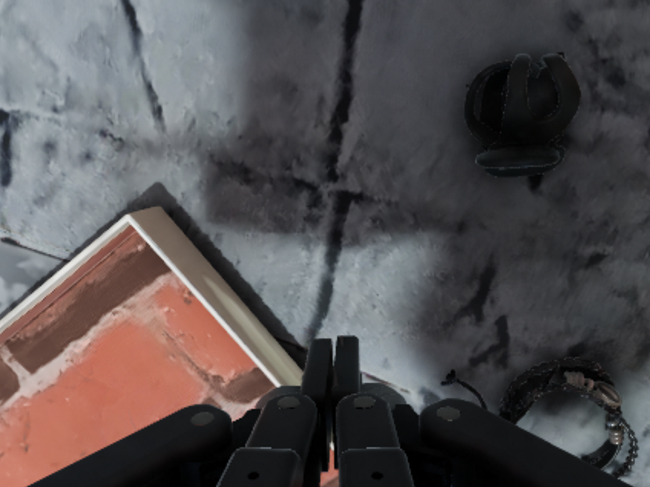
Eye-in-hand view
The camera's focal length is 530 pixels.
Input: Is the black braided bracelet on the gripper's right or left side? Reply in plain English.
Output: Pretty sure it's right.
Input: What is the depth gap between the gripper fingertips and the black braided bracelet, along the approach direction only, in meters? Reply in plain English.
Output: The black braided bracelet: 0.089 metres.
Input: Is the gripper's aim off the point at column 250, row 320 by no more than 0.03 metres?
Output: no
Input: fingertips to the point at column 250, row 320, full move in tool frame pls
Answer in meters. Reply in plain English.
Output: It's 0.045 metres to the left, 0.021 metres down and 0.088 metres forward.
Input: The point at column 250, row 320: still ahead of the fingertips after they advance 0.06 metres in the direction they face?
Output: yes
